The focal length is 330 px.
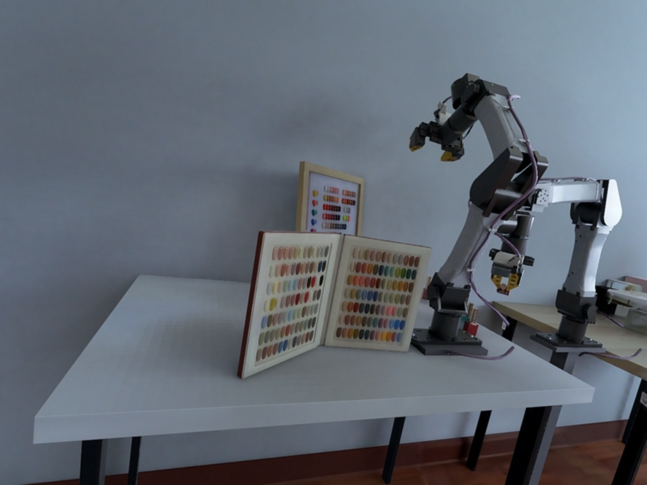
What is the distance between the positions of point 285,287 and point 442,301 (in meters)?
0.42

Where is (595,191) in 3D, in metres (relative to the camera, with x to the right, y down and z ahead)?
(0.700, -0.131, 0.846)

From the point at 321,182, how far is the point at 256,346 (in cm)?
52.8

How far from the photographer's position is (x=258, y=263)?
489 millimetres

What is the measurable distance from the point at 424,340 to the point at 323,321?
255 millimetres

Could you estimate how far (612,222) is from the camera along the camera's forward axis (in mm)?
862

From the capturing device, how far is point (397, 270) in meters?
0.68

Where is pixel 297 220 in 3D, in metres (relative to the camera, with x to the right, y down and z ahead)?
(-0.067, -0.057, 0.857)

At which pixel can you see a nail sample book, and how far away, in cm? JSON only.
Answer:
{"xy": [295, 310], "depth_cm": 58.5}

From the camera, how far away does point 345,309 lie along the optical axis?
67.5 cm

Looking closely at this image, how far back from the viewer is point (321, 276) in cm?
62.4

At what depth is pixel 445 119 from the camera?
91.9 centimetres

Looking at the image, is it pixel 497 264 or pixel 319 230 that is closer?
pixel 497 264

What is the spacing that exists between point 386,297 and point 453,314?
204mm

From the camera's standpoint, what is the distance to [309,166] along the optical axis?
858mm

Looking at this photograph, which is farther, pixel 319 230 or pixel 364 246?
pixel 319 230

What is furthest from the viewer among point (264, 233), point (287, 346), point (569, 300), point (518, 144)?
point (569, 300)

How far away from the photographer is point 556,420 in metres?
0.98
